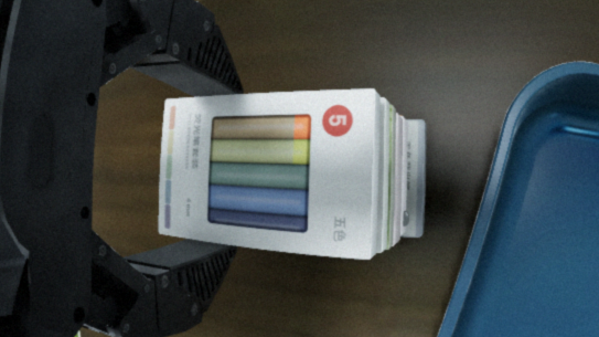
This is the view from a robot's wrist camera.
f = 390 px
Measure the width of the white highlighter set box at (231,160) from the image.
About 0.074 meters, judging by the image.

